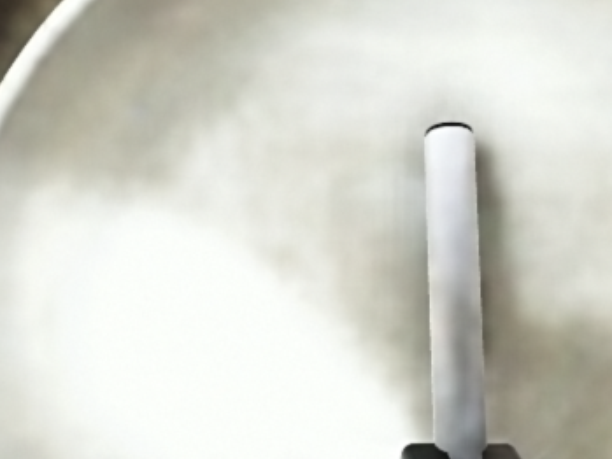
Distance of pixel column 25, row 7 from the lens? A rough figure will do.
roughly 7 inches

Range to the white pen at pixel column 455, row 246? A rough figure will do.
roughly 7 inches

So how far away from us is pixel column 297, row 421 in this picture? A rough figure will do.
roughly 8 inches

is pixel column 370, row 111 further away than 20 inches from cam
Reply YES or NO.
NO

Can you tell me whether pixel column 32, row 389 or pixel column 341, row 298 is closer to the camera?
pixel column 32, row 389

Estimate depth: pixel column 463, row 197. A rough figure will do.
roughly 7 inches

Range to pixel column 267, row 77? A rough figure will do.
roughly 7 inches

